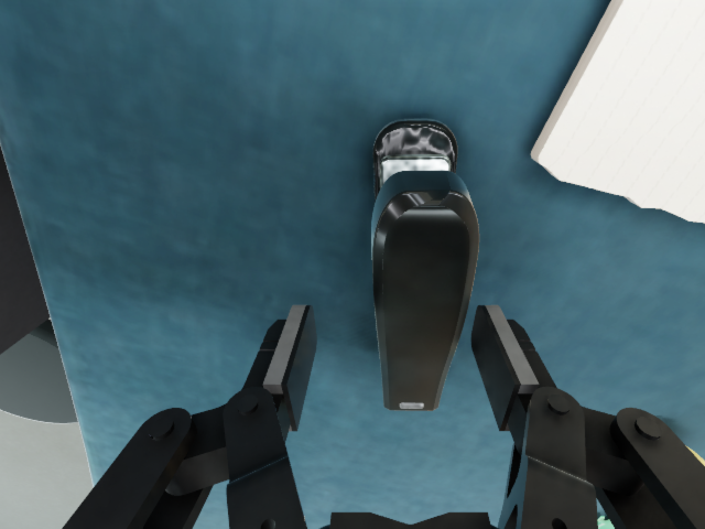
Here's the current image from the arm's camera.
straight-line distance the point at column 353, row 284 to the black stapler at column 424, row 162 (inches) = 2.7
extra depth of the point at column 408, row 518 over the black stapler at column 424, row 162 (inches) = 6.7
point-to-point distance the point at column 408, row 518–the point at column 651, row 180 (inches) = 12.5
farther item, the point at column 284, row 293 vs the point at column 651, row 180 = point at column 284, row 293
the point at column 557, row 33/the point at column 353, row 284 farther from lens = point at column 353, row 284
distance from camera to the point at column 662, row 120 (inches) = 4.0
